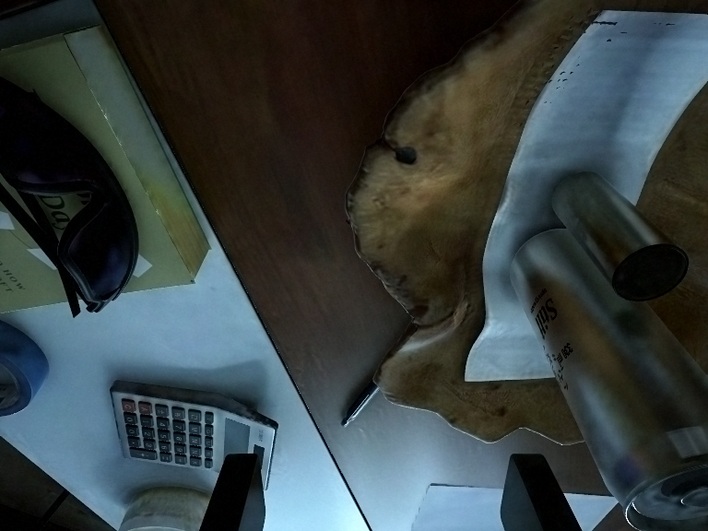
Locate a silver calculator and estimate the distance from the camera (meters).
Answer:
(221, 419), 0.378 meters

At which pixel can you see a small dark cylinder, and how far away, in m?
(642,272), 0.195 m

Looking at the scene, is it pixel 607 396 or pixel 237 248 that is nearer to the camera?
pixel 607 396

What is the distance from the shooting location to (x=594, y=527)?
525 mm

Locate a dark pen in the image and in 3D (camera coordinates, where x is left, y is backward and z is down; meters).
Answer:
(358,403), at (-0.004, -0.376, 0.117)

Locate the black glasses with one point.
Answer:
(29, 151)

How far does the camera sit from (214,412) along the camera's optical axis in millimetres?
374

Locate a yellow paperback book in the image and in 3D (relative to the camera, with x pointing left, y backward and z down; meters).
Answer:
[87, 73], at (0.122, -0.201, -0.088)

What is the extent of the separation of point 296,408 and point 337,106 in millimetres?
267

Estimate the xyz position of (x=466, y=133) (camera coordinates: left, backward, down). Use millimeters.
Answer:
(-52, -206, -62)

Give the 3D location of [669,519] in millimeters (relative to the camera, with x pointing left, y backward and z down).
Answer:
(-125, -175, 100)

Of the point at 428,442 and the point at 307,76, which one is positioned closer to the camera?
the point at 307,76

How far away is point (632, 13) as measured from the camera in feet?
0.571

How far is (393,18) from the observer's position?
218mm

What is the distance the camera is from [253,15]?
21.7 centimetres

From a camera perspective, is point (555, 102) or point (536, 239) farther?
point (536, 239)

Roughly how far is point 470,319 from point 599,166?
0.121 meters

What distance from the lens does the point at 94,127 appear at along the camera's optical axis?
0.211 metres

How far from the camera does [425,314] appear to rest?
265 mm

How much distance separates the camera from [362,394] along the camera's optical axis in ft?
1.228

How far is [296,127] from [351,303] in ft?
0.439

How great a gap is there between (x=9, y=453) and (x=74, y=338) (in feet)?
3.697
